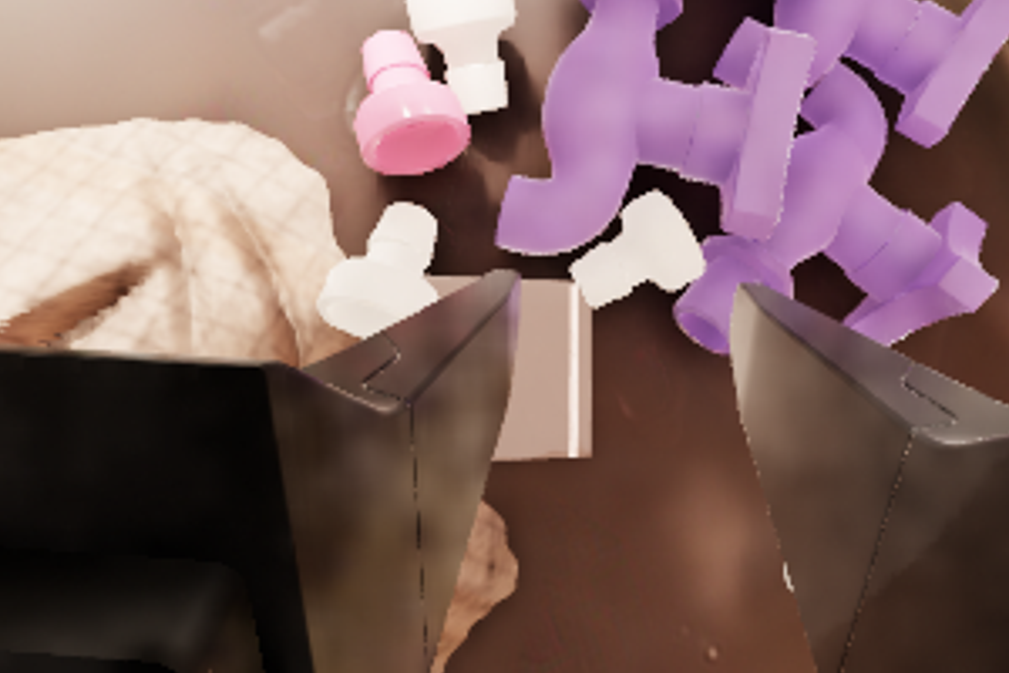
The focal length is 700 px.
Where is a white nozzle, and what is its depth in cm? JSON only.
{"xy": [398, 270], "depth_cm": 14.3}
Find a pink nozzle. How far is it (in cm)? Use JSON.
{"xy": [432, 132], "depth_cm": 16.7}
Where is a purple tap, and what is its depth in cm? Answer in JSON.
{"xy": [590, 156], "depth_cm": 16.0}
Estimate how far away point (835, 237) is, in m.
0.18
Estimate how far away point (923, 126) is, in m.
0.18
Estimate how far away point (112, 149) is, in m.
0.15
